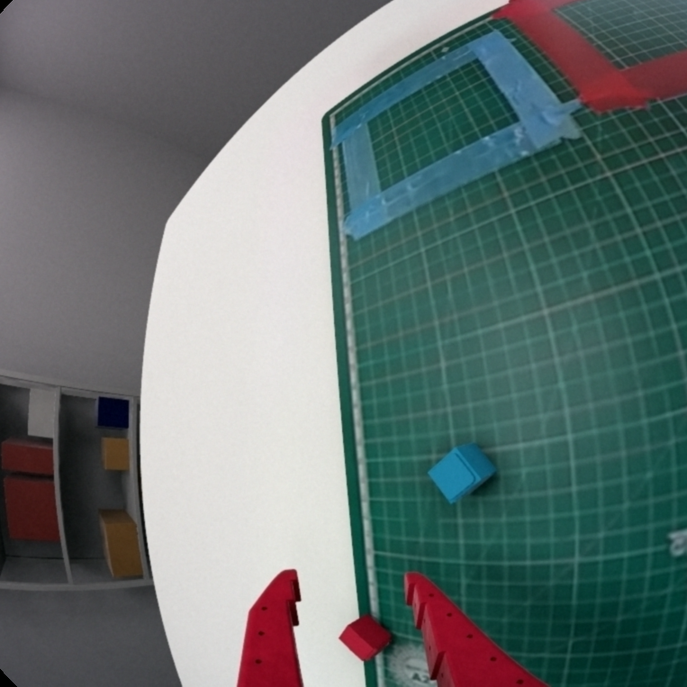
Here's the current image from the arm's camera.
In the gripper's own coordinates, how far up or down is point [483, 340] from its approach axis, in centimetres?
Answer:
up 7.6 cm
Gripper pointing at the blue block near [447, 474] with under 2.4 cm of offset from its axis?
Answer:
nope
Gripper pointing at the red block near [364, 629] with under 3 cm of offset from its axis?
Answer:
nope
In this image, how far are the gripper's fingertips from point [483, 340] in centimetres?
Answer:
about 10.4 cm
